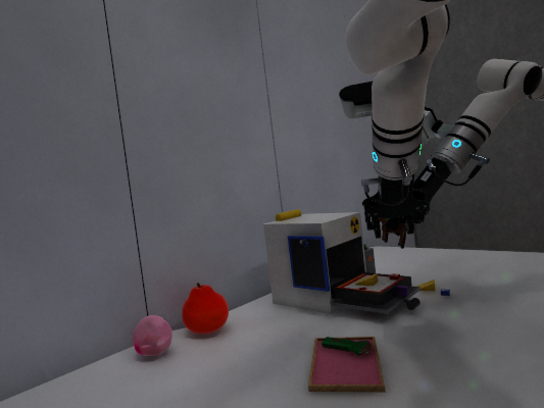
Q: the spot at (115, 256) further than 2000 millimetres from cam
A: No
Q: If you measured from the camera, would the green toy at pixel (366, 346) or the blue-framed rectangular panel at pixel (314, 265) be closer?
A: The green toy
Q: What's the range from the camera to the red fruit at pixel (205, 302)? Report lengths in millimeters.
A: ~686 millimetres
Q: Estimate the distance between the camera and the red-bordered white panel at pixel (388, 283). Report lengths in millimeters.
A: ~740 millimetres
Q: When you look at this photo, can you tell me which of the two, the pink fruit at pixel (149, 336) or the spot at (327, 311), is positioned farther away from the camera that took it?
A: The spot at (327, 311)
